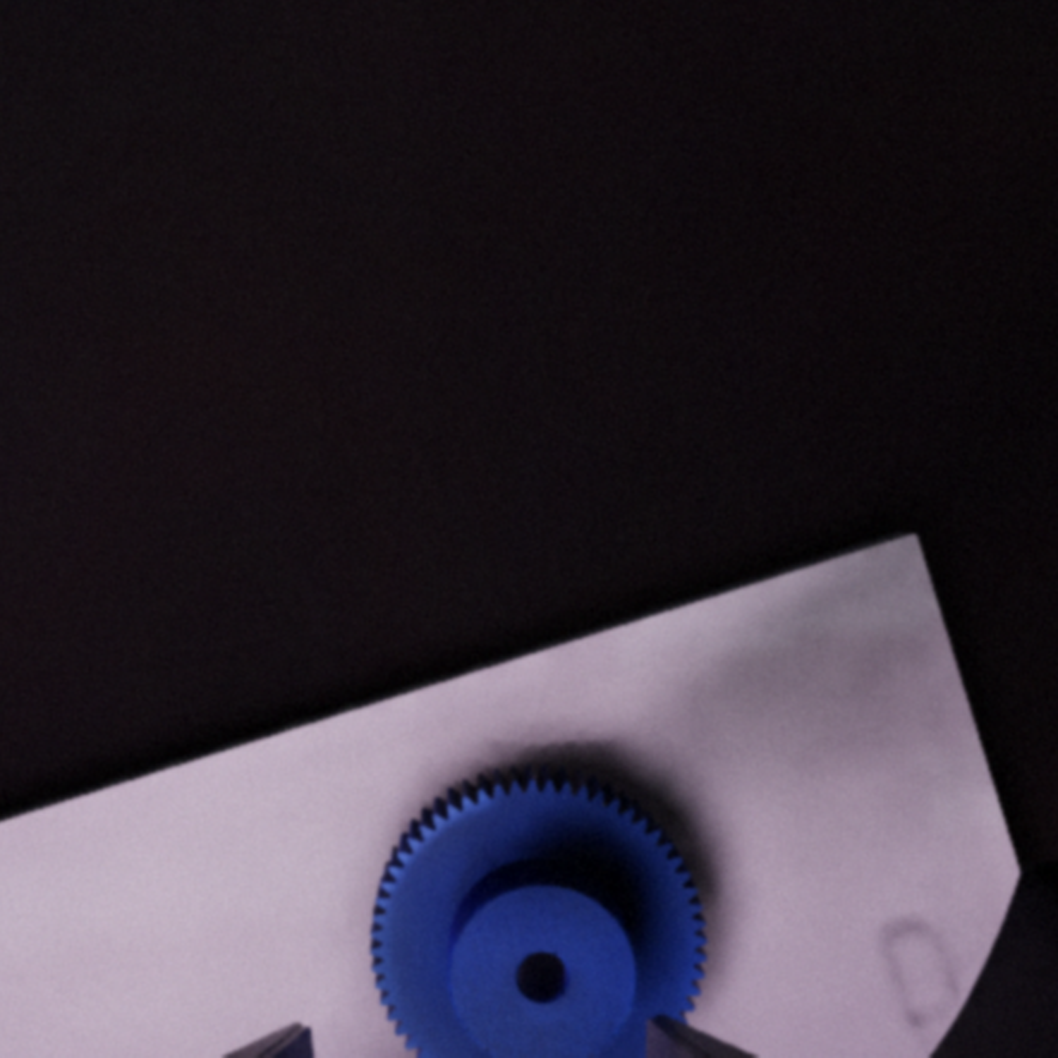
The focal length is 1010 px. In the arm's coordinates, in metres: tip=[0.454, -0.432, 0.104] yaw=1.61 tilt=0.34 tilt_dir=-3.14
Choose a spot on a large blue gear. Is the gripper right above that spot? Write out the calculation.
Large blue gear: pixel (570, 970)
Spot straight below the gripper: (476, 948)
Gap right in the image: about 0.016 m
Gap up in the image: about -0.005 m
Image right, in the arm's axes = (cos(yaw), sin(yaw)) = (cos(1.61), sin(1.61)) = (-0.039, 0.999)
Image up, in the arm's axes = (-sin(yaw), cos(yaw)) = (-0.999, -0.039)
Move = gap right * image right + gap up * image up = 0.016 * (-0.039, 0.999) + (-0.005) * (-0.999, -0.039) = (0.004, 0.016) m
New position = tip + move = (0.454, -0.432) + (0.004, 0.016) = (0.458, -0.416) m
Length of the move = sqrt(0.004^2 + 0.016^2) = 0.016 m
Lined up (within 0.02 m)? 0.016 < 0.02, so yes
